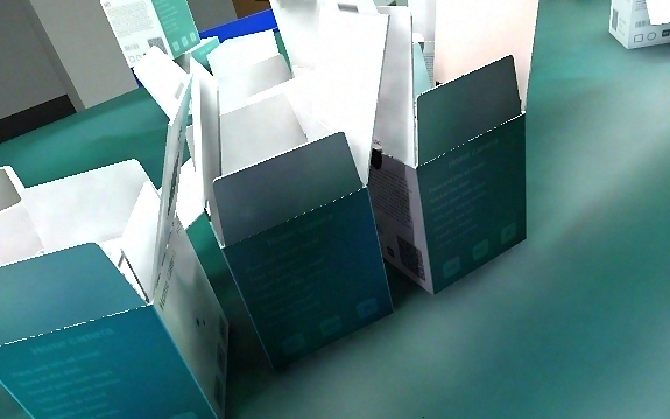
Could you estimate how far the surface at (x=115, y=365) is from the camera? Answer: 234 mm
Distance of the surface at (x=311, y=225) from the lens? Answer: 263 mm
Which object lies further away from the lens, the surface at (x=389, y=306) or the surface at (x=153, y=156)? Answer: the surface at (x=153, y=156)
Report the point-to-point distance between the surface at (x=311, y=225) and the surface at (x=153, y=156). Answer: 487 mm
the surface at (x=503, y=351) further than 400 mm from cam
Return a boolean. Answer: false
